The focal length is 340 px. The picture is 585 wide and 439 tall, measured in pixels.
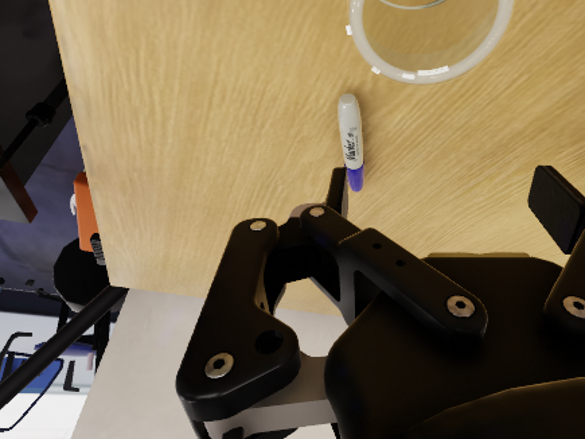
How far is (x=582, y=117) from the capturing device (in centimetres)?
25.6

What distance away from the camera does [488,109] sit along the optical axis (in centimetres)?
26.9

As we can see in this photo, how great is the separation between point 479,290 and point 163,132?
348 millimetres

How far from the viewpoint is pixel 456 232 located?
47.5 centimetres

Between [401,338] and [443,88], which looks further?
[443,88]

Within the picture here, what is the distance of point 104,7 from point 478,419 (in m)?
0.311

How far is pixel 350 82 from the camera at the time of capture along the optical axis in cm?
27.2

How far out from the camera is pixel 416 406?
63 millimetres

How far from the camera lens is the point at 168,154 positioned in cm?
39.9

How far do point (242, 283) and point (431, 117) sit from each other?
264 millimetres

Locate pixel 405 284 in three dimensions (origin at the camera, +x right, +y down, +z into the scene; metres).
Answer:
(0.027, 0.015, 0.078)

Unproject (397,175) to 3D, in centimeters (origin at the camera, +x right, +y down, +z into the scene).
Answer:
(12.4, -5.1, 37.4)

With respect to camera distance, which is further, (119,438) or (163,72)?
(119,438)

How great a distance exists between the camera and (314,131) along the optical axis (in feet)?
1.087

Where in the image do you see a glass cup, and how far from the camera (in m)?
[457,7], 0.124 m

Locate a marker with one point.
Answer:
(354,173)

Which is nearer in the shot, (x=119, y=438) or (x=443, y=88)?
(x=443, y=88)

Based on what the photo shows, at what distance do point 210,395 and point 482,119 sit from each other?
12.09 inches

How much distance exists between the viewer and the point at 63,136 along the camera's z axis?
5.498 feet
